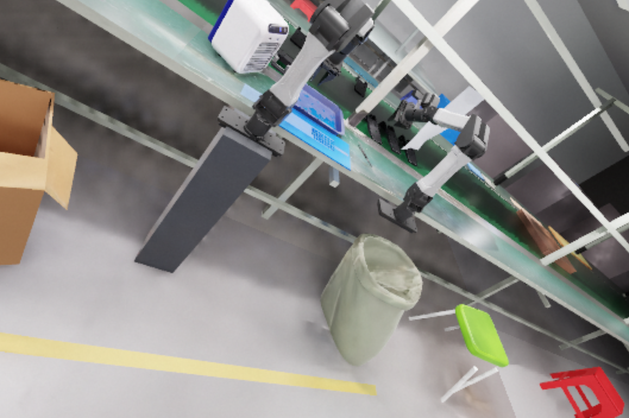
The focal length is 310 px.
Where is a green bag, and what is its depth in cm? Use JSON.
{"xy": [375, 265], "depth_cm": 159.2}
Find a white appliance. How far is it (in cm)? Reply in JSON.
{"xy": [243, 46], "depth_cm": 96.1}
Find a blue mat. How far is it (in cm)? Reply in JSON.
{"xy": [325, 144], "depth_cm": 114.5}
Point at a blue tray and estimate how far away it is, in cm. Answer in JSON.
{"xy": [319, 100], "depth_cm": 134.7}
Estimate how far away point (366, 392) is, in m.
1.482
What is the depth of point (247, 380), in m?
1.165
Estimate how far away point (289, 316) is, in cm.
145.4
